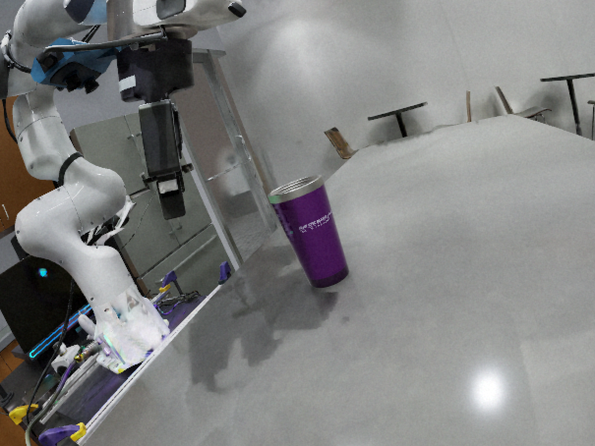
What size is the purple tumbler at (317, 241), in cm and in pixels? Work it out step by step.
Physical span ≈ 17.2 cm
Opposite edges: (292, 181), (336, 283)
Span in pixels = √((336 - 292)² + (283 - 181)²) = 111 px
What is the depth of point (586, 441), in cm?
16.2
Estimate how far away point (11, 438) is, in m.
1.028
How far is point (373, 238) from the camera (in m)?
0.624
